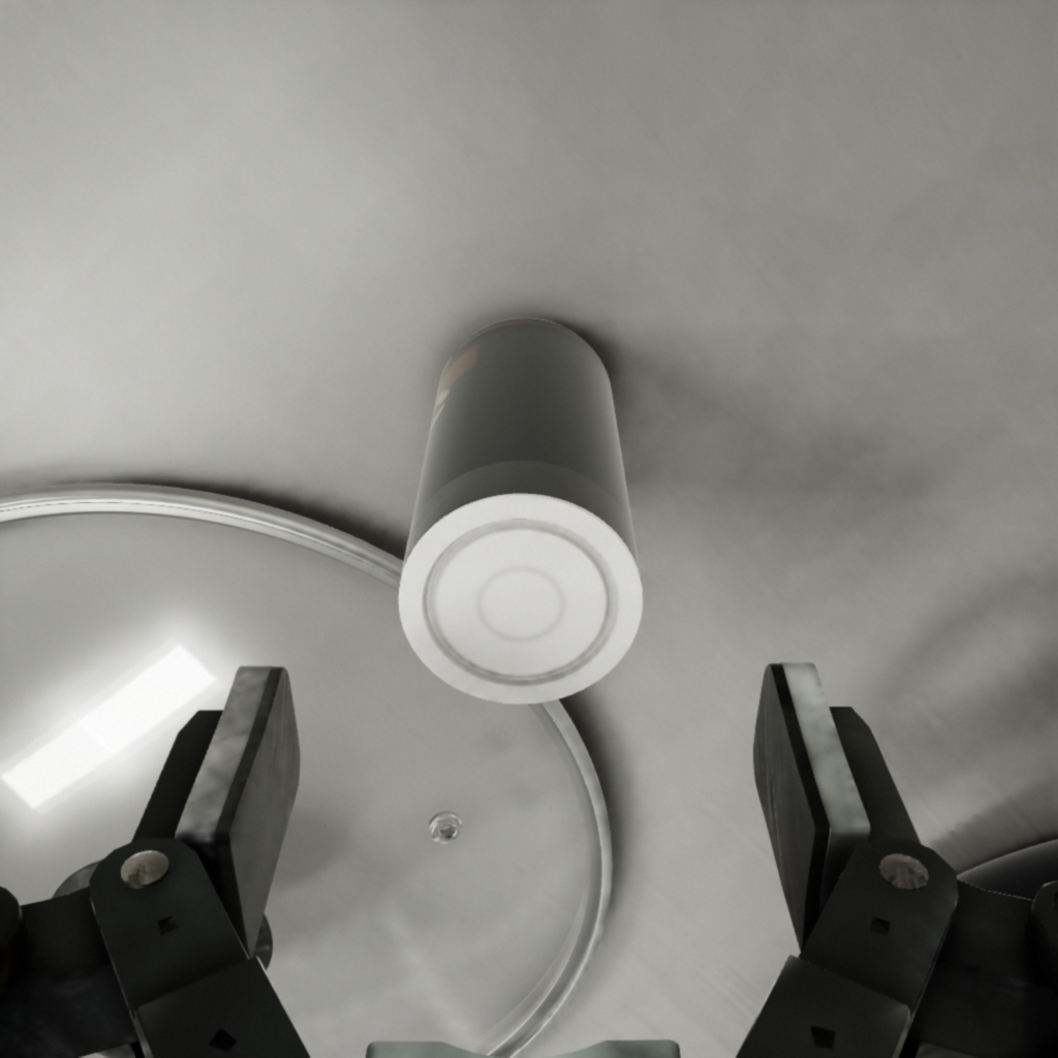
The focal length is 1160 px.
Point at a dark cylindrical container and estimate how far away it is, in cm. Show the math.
Pixel: (563, 410)
Opposite edges: (431, 424), (616, 425)
Size in pixels = √((616 - 431)² + (425 - 424)²) = 185 px
True size ≈ 3.7 cm
Distance from the camera = focal length × true size / size in pixels = 1160 × 3.7 / 185 = 23.2 cm
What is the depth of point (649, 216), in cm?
25.2
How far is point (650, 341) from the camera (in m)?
0.266
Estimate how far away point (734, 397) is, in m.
0.273
